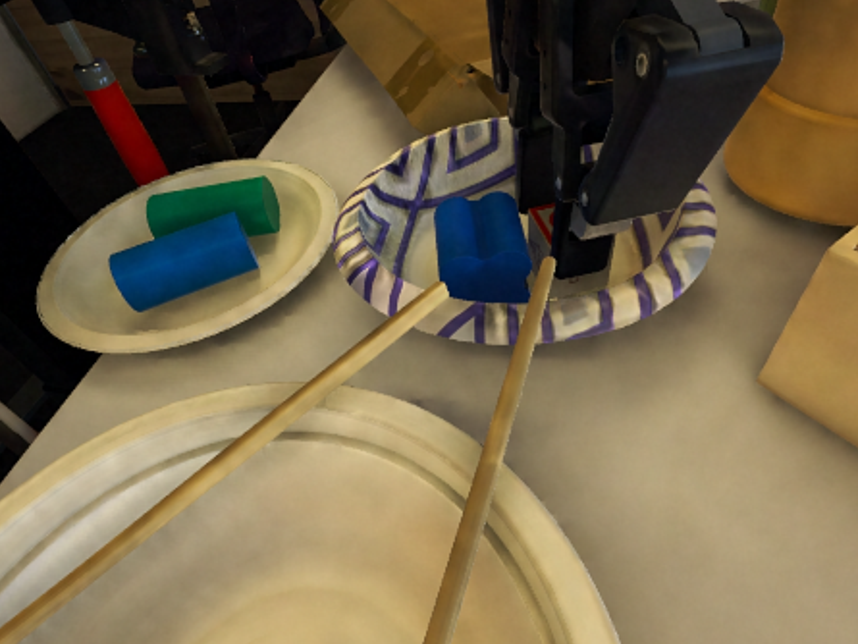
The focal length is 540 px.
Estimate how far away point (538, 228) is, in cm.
21.5
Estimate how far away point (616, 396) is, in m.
0.195
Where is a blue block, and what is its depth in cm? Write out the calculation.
Position in the image: (153, 280)
Edges: (118, 286), (248, 238)
Size in pixels = √((248 − 118)² + (286 − 238)²) = 139 px
True size ≈ 6.0 cm
Distance from the camera = focal length × true size / size in pixels = 540 × 6.0 / 139 = 23.3 cm
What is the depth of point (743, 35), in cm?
10.8
